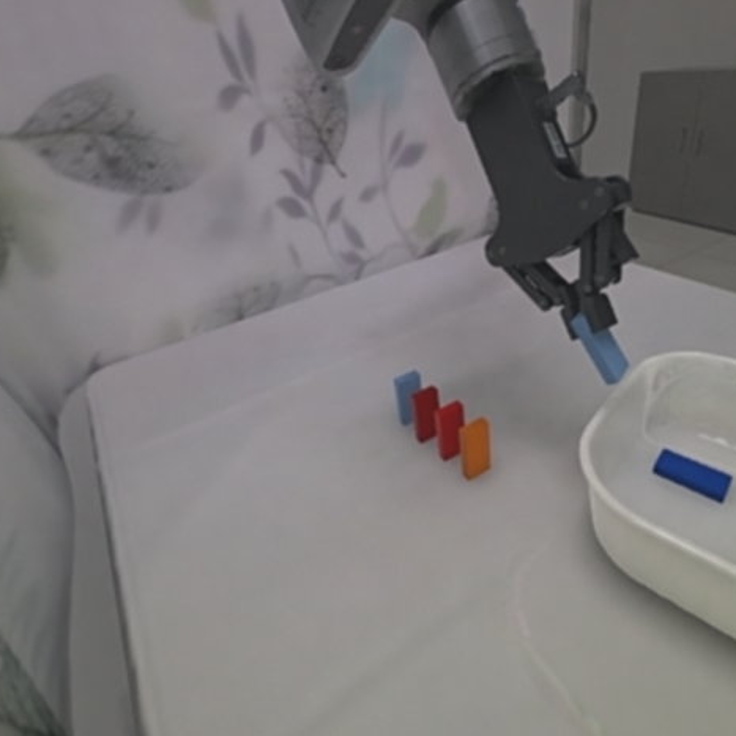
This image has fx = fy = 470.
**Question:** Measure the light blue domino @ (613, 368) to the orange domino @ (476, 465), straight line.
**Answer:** 116 mm.

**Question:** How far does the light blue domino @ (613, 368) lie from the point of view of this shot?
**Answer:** 239 mm.

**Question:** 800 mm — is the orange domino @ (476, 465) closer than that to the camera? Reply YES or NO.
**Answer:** YES.

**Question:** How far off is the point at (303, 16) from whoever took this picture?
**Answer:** 216 mm.

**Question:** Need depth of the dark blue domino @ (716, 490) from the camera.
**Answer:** 256 mm.

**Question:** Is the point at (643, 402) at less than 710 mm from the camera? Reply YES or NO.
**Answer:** YES.

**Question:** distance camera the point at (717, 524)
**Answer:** 248 mm.

